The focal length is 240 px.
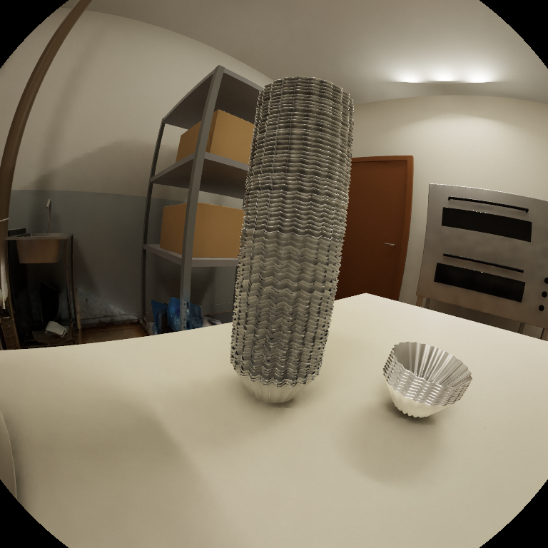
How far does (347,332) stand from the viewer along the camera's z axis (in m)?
0.24

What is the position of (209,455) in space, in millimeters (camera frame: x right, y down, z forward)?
(-28, 78, 78)

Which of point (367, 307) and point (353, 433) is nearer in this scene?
point (353, 433)

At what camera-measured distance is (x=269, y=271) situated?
0.10 meters

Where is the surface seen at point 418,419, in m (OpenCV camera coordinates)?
(0.087, 0.087, 0.104)

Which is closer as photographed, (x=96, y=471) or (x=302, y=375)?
(x=96, y=471)

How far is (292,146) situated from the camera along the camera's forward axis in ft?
0.29

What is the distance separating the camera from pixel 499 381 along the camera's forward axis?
0.13 metres

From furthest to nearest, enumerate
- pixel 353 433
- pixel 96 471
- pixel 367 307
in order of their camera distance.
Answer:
pixel 367 307
pixel 353 433
pixel 96 471

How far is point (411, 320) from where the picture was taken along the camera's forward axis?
0.31 m

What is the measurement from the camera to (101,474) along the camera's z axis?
0.05 metres

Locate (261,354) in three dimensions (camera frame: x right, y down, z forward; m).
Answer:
(-0.006, 0.039, 0.109)

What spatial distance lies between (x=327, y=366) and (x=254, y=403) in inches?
2.88

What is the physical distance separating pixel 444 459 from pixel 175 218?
1.44 meters

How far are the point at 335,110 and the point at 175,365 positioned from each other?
177 mm

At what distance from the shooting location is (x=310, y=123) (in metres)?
0.09

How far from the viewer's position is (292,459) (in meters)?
0.08

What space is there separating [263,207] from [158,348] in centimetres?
13.5

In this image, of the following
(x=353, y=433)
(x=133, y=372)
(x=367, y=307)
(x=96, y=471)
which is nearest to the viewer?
(x=96, y=471)

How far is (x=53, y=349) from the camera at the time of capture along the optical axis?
11.4 cm

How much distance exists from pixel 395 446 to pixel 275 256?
0.11 metres

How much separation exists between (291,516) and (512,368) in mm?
266
